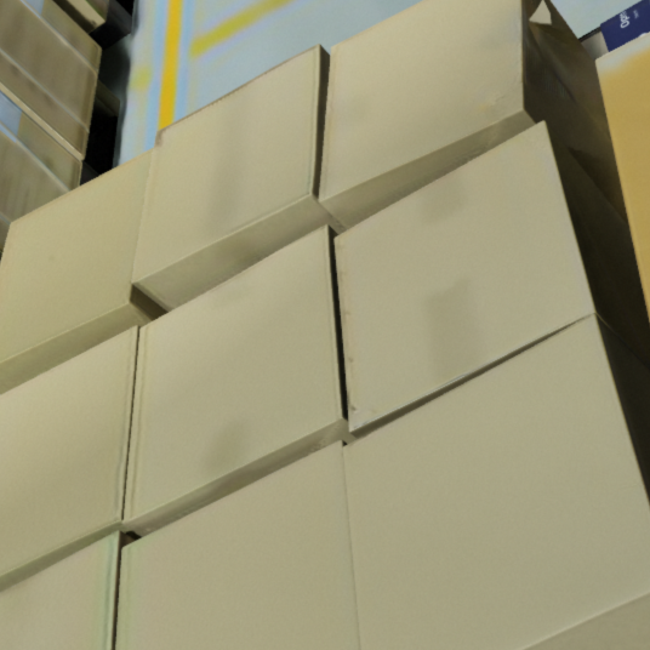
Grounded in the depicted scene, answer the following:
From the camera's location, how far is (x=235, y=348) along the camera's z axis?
1377 mm

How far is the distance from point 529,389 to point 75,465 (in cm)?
54.0

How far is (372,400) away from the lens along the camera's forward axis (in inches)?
47.74

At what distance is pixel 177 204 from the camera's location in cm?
159.0

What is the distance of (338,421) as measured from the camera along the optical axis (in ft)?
4.042

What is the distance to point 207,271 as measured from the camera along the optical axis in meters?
1.538

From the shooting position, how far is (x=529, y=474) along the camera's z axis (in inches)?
41.57

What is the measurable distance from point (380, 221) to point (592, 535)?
46.5 cm

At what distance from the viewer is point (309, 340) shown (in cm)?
131.3

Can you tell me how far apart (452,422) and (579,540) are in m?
0.179

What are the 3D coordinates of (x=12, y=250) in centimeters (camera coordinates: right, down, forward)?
(-40.9, -9.9, 177.4)

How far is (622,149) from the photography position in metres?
1.145

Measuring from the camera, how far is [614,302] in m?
1.179

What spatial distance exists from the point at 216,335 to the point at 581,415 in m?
0.478

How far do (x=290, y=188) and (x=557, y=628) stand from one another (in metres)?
0.653

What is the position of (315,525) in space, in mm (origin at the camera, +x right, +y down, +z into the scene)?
(-7, 171, 1174)

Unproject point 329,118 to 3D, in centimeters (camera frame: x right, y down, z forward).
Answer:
(0.5, -23.6, 151.6)

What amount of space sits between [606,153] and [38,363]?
0.719 meters
